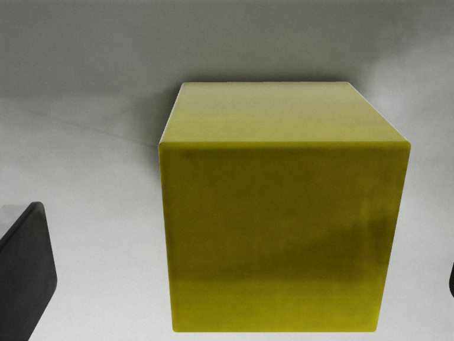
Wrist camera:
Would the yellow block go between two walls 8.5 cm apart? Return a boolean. true
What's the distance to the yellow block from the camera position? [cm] It's roughly 8.5 cm from the lens.
